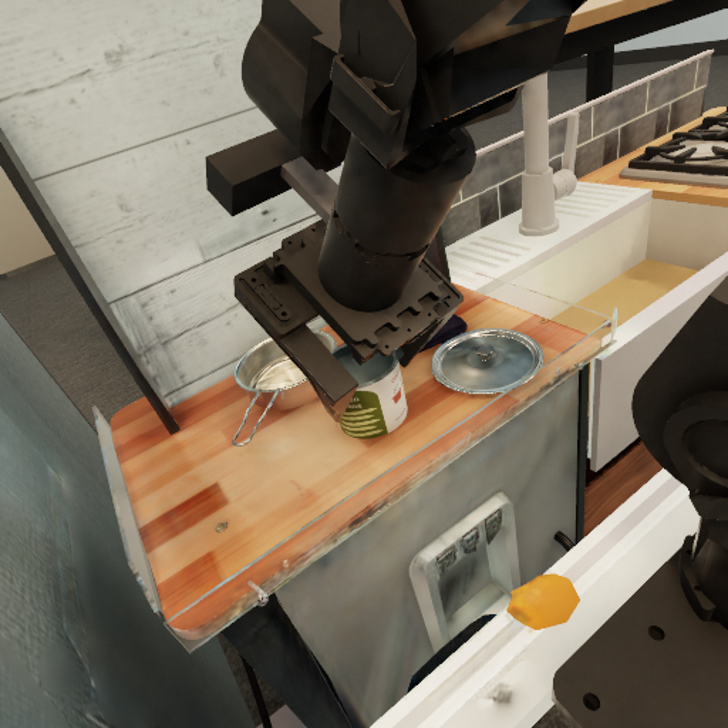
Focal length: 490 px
Q1. Which is the closer of the two, the silver metal pot at (275,370) or the silver pot lid at (479,368)?
A1. the silver pot lid

Q2. Check whether point (488,50) lies at a greater depth than point (529,111). (Y/N)
A2. N

Q3. depth from camera for point (131,479)
A3. approximately 16.1 inches

Q4. From where this photo was taken, how far away is the tap lever at (569,155)?
A4. approximately 23.6 inches

Q5. Estimate the camera's range to the tap spout at (531,110).
A5. approximately 21.1 inches

Q6. Guess how far point (691,482) is from the lens.
A6. approximately 6.0 inches

Q7. how far away is point (708,680) from the camera in this shot
A7. approximately 7.2 inches

Q8. If you measured from the camera, how much farther would point (359,255) be than point (450,44)?
A8. approximately 4.2 inches

